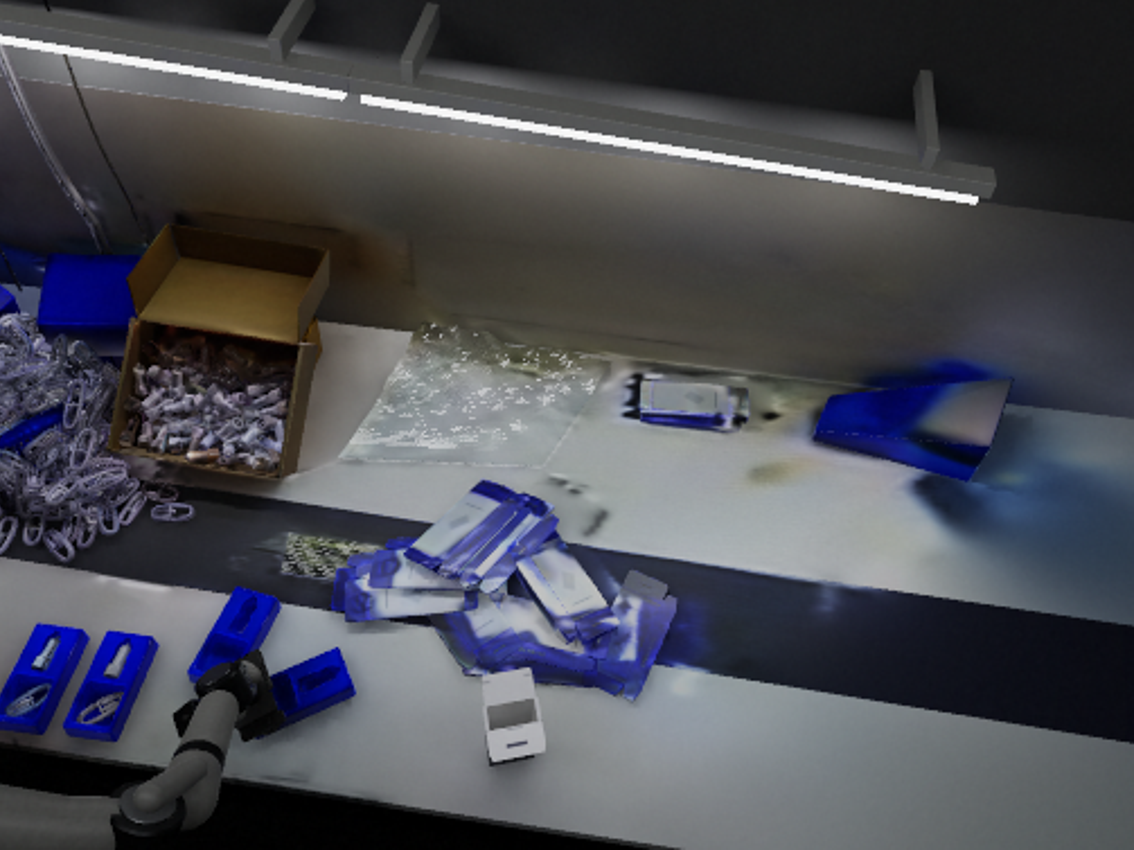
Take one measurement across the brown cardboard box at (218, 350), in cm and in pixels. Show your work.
Physical span ~ 33.6 cm
Edges: (126, 336), (315, 365)
Span in pixels = sqrt((315 - 126)**2 + (365 - 336)**2) = 191 px
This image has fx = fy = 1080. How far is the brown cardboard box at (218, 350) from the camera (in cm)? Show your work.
Distance from the camera = focal length * physical span / span in pixels = 1080 * 33.6 / 191 = 190.0 cm
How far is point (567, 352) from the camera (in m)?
2.289
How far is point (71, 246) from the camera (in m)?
2.183
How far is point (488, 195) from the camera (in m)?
2.014
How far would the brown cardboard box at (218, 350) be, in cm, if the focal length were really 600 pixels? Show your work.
Distance from the camera = focal length * physical span / span in pixels = 600 * 33.6 / 191 = 105.5 cm
